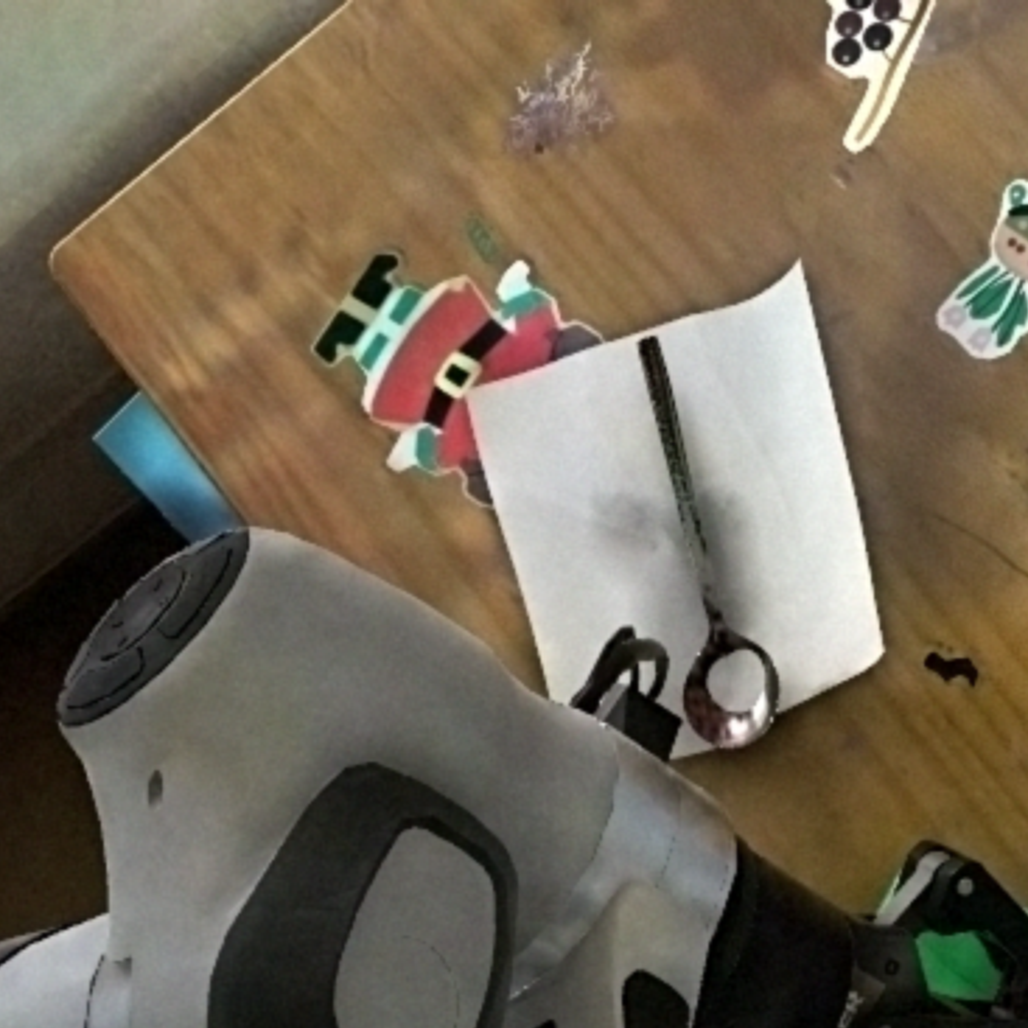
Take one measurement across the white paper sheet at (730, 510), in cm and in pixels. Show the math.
True size ~ 12.9 cm
Endpoints: (515, 573), (850, 476)
Size in pixels = sqrt((850 - 515)**2 + (573 - 476)**2) = 349 px
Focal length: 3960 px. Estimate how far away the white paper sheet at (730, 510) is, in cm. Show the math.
Distance from the camera = focal length * true size / size in pixels = 3960 * 12.9 / 349 = 146.4 cm
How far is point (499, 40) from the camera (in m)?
1.464
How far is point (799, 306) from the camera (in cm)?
139.8
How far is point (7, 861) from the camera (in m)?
2.442
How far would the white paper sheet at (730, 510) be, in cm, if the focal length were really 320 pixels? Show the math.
Distance from the camera = focal length * true size / size in pixels = 320 * 12.9 / 349 = 11.8 cm
